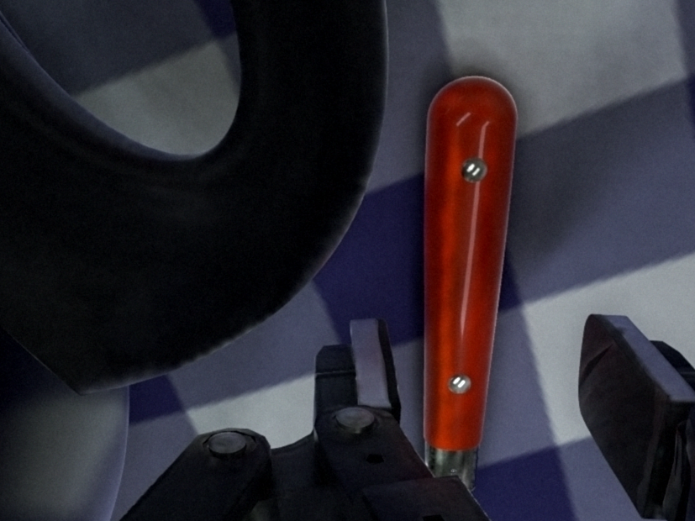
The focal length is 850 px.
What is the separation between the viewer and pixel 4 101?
2.76 inches

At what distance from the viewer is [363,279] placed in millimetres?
198

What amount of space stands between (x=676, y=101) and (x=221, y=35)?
0.094 meters

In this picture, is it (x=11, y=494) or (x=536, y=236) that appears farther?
(x=536, y=236)

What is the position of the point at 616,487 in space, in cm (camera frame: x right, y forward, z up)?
(6.9, 21.9, -5.8)

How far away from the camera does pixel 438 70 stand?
0.585 ft

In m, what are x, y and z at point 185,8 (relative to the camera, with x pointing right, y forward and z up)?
(-0.033, 0.175, 0.051)

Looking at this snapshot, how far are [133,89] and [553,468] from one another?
138mm

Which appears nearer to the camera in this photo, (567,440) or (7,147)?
(7,147)

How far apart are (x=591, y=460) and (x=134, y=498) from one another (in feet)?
0.398

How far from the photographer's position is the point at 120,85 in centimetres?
18.1

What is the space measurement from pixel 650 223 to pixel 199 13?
10.6 centimetres

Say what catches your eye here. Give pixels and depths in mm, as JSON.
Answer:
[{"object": "spoon", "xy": [481, 186], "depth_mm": 174}]

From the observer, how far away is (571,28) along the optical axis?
0.174 m

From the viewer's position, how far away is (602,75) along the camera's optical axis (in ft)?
0.584

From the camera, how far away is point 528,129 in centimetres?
18.3

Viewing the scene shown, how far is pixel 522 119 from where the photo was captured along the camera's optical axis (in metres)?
0.182

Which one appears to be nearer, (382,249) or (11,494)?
(11,494)
